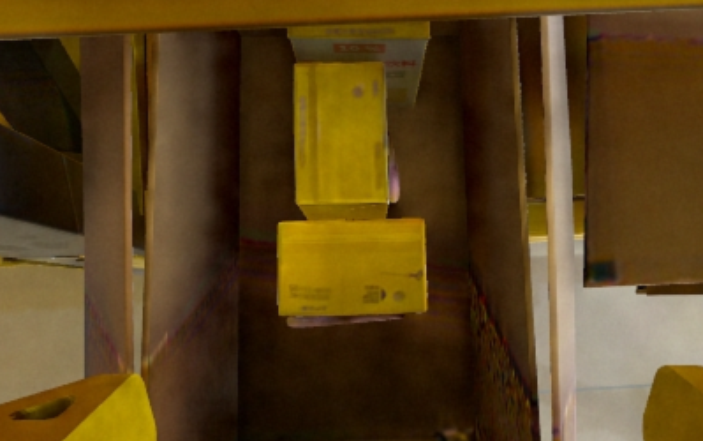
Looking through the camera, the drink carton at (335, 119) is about 11.5 inches away.
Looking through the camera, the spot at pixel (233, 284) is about 14.8 inches away.
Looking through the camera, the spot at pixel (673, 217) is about 10.0 inches away.
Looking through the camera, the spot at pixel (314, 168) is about 11.4 inches away.
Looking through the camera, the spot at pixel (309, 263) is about 11.2 inches away.
